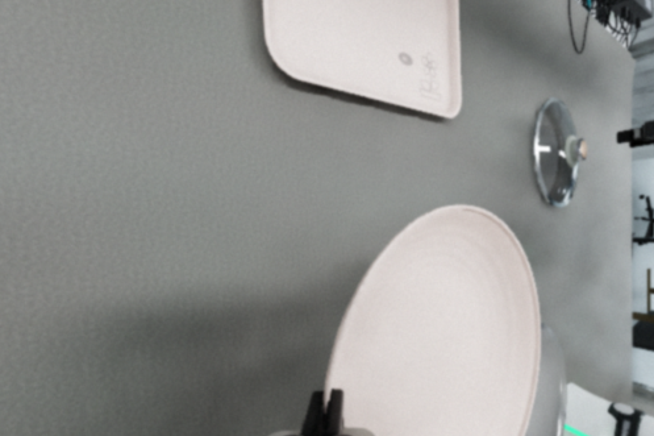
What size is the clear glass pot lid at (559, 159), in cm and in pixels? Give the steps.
True size ≈ 24.3 cm
Endpoints: (559, 100), (559, 208)
Apparent size = 208 - 100 = 108 px
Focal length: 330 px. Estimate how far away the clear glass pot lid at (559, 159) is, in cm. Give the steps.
Depth = focal length × true size / apparent size = 330 × 24.3 / 108 = 74.2 cm
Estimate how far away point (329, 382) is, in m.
0.139
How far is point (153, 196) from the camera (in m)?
0.267
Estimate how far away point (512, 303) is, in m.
0.264
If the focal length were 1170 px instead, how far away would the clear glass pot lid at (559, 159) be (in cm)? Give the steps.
Depth = focal length × true size / apparent size = 1170 × 24.3 / 108 = 263.2 cm
